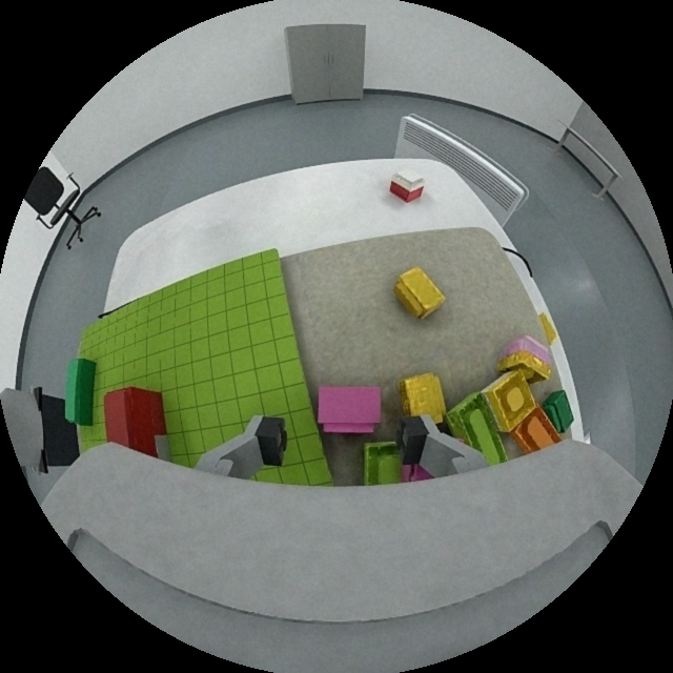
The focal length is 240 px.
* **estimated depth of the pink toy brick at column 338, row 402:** 12cm
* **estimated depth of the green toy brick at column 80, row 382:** 12cm
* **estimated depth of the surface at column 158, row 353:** 15cm
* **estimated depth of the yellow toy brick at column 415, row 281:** 16cm
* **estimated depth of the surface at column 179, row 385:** 14cm
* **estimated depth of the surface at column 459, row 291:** 17cm
